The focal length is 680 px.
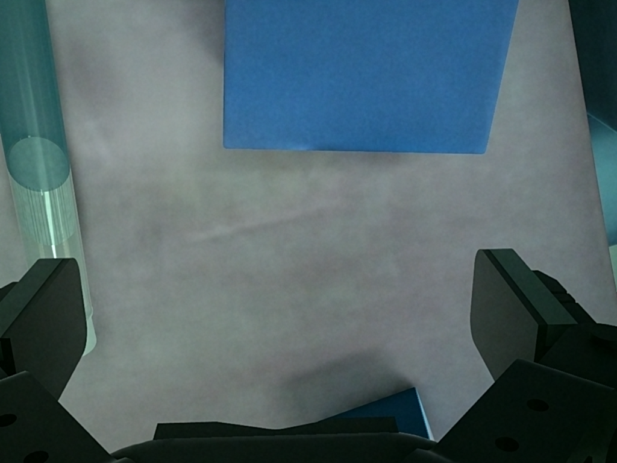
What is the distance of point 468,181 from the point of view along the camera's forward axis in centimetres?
25.6

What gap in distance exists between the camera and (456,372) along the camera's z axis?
0.297 meters

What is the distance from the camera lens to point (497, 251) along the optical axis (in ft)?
0.461

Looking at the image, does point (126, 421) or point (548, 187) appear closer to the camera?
point (548, 187)

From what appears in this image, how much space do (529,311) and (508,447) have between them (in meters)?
0.045

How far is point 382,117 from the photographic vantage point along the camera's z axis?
0.552ft

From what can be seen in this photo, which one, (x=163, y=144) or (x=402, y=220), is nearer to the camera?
(x=163, y=144)

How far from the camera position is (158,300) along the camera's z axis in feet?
0.883

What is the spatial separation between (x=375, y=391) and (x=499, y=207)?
99mm

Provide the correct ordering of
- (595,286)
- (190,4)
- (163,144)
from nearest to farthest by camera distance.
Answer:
(190,4) → (163,144) → (595,286)

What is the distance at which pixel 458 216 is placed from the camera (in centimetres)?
26.2

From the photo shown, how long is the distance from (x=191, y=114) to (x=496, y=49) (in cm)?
11.3

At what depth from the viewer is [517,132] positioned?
24.8 centimetres

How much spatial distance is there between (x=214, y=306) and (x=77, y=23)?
11.7cm

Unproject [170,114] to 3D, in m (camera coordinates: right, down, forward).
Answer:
(-0.048, -0.041, 0.236)

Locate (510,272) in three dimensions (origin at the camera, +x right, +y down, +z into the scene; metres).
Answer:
(0.039, 0.008, 0.130)

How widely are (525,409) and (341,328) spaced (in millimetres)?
205

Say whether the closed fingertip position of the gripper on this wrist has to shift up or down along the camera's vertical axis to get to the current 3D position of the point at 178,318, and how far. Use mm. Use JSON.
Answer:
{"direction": "down", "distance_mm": 23}

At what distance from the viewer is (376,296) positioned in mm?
276

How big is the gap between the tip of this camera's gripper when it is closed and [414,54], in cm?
6.3

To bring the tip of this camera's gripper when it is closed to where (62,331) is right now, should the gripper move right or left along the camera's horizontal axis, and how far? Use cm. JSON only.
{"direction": "left", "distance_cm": 4.2}

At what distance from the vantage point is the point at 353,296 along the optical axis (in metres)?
0.275

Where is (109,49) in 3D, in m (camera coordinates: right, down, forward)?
(-0.066, -0.060, 0.224)

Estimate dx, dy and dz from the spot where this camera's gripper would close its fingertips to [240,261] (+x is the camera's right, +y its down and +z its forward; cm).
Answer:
(-2.0, 0.0, 11.1)

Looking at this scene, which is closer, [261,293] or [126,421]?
[261,293]

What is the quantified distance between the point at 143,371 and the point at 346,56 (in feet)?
0.582

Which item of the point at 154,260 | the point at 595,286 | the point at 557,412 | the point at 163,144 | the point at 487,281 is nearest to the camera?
the point at 557,412
